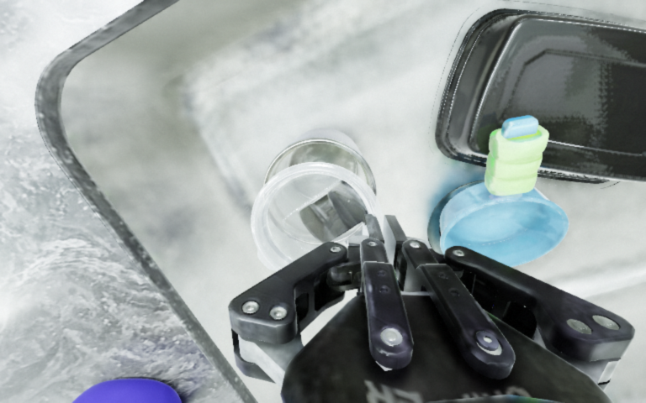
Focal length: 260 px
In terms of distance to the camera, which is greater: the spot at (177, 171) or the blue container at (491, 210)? The blue container at (491, 210).
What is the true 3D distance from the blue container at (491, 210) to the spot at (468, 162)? 6.1 centimetres.
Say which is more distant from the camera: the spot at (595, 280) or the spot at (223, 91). The spot at (595, 280).
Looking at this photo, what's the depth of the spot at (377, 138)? 27.6 centimetres.
